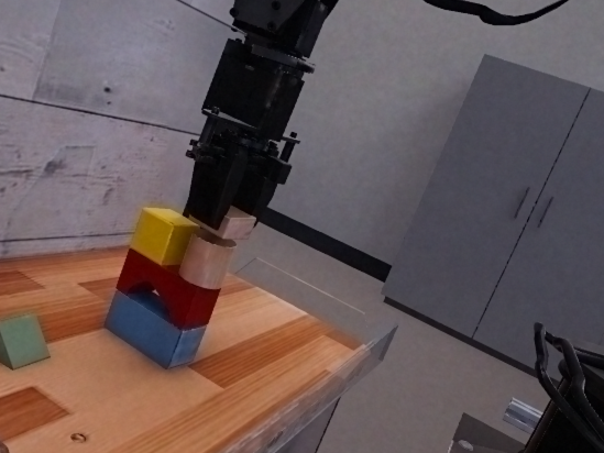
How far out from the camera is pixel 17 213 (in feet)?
1.540

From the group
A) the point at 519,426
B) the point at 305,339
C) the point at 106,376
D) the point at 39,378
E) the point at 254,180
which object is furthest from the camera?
the point at 519,426

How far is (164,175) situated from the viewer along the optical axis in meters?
0.617

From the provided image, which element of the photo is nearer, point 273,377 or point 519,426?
point 273,377

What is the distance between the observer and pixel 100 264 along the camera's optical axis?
543 millimetres

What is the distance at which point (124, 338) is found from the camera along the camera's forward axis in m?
0.422

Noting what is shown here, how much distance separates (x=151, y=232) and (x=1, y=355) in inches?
4.59

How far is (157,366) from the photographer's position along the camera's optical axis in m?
0.409

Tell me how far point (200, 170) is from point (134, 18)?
0.609 ft

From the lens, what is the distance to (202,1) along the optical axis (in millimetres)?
560

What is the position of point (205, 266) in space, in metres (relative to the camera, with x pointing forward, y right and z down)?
(0.397, -0.060, 0.025)

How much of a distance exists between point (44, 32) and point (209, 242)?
0.183 metres

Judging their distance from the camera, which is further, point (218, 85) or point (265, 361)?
point (265, 361)

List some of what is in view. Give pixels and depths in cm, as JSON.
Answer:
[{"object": "plain wooden block", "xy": [242, 225], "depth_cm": 40.2}, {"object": "plain wooden cylinder", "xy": [198, 271], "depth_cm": 39.8}, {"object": "green triangular block", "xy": [15, 343], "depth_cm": 34.8}, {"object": "red arch", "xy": [190, 305], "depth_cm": 39.9}, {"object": "blue block", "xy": [163, 340], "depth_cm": 40.8}]

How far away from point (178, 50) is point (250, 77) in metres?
0.203

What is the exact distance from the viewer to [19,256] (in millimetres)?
490

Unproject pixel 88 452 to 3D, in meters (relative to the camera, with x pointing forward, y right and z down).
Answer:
(0.301, -0.101, 0.107)

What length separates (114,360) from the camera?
1.297ft
